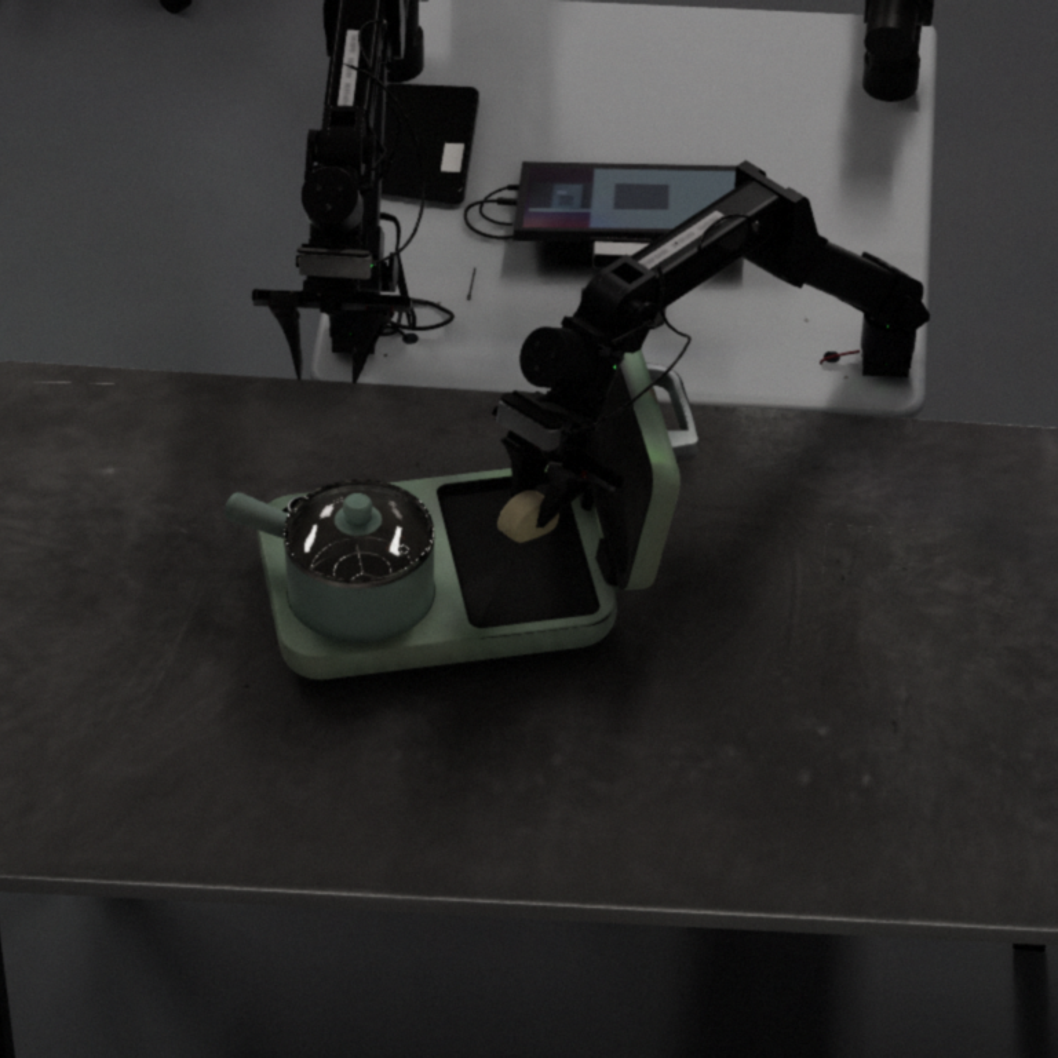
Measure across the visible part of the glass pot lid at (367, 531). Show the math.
Real size ≈ 15.7 cm
Edge pixels: (283, 531), (433, 531)
Apparent size = 433 - 283 = 150 px
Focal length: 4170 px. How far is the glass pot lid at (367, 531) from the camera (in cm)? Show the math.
Distance = focal length · real size / apparent size = 4170 · 15.7 / 150 = 436.5 cm
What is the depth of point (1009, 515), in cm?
455.9
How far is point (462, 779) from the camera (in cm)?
428.6
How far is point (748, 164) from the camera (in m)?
4.391
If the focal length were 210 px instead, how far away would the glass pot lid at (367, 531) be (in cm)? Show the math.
Distance = focal length · real size / apparent size = 210 · 15.7 / 150 = 22.0 cm
